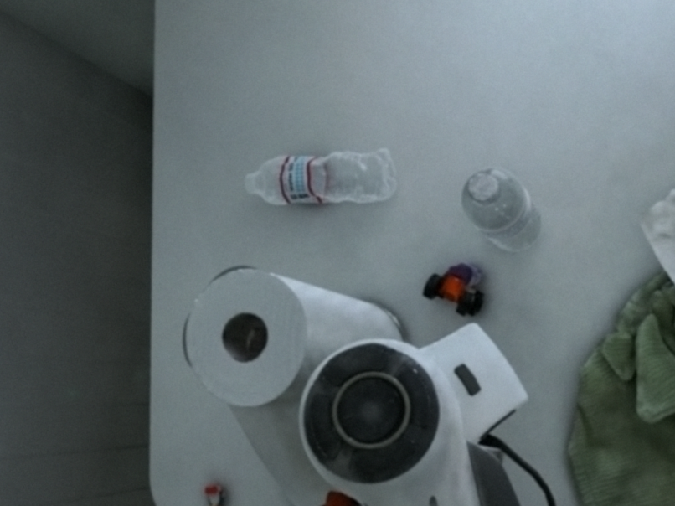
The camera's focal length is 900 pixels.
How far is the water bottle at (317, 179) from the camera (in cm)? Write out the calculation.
True size: about 18.7 cm
Opposite edges: (245, 184), (396, 174)
Apparent size = sqrt((396 - 245)^2 + (184 - 174)^2) = 151 px
Distance from the camera = focal length * true size / apparent size = 900 * 18.7 / 151 = 111.5 cm
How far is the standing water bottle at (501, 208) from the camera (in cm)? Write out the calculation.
True size: about 6.1 cm
Opposite edges: (479, 231), (524, 187)
Apparent size = sqrt((524 - 479)^2 + (231 - 187)^2) = 63 px
Distance from the camera = focal length * true size / apparent size = 900 * 6.1 / 63 = 87.1 cm
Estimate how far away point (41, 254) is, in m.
1.633
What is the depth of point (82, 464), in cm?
167.2
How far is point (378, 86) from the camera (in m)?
1.107
